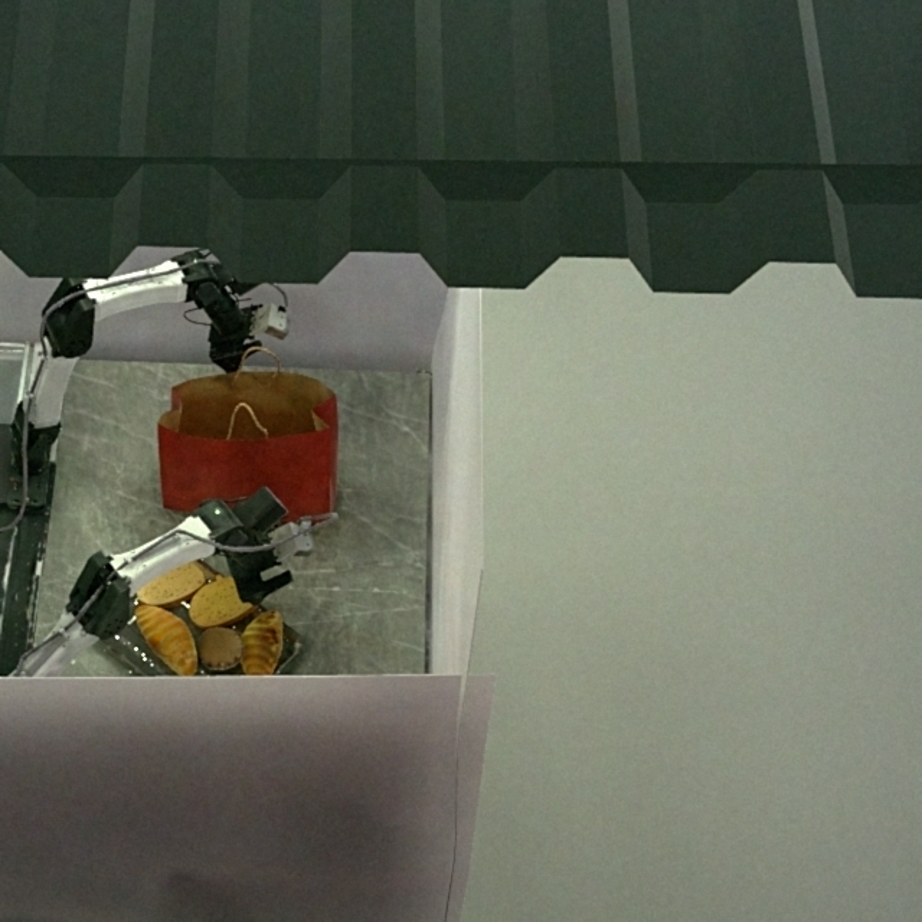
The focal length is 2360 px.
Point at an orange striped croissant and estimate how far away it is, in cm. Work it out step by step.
Location: (163, 623)
Endpoints: (139, 607), (197, 665)
Size in pixels = √((197 − 139)² + (665 − 607)²) = 82 px
Real size ≈ 15.6 cm
Distance = focal length × real size / size in pixels = 2360 × 15.6 / 82 = 449.0 cm
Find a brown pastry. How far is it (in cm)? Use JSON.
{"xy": [228, 643], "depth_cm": 422.4}
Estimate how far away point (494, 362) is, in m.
5.639
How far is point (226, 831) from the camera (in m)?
3.638
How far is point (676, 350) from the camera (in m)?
5.696
